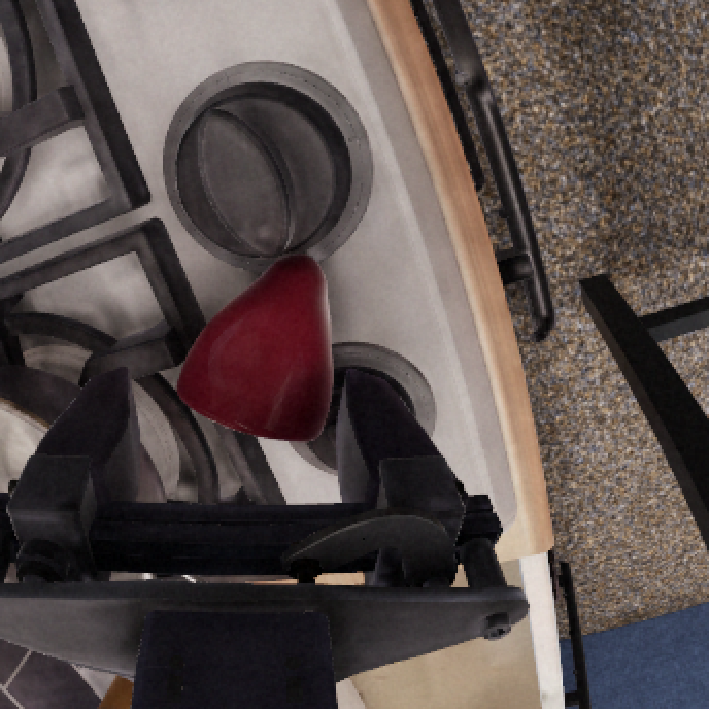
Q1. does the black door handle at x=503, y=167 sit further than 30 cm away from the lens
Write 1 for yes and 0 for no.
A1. 0

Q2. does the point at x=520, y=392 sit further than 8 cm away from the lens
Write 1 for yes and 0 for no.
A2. 1

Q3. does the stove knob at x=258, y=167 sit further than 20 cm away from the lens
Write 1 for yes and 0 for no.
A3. 0

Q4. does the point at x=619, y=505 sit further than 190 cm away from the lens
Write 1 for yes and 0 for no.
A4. 0

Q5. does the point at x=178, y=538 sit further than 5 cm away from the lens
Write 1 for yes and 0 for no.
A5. 1

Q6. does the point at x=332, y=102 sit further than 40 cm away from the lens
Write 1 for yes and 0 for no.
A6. 0

